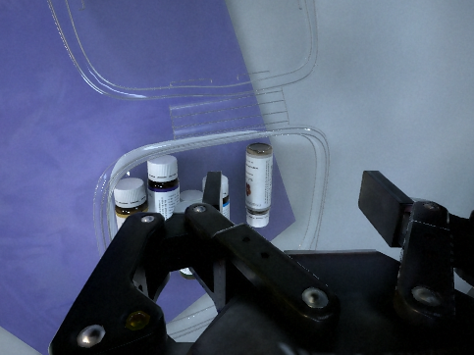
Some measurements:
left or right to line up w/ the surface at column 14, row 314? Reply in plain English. Confirmed: left.
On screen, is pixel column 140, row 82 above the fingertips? Yes.
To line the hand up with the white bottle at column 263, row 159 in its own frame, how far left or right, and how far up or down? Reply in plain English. Go 0.1 in left and 0.9 in down.
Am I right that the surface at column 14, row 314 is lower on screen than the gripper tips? Yes.
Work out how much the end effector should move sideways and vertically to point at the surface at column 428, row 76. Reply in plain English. Correction is 8.9 in right and 1.0 in up.
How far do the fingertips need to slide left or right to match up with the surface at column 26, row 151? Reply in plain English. Estimate: 6.3 in left.
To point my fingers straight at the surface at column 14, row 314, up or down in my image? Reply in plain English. Down, in the camera frame.
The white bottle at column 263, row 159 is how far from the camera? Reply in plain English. Depth: 10.6 in.
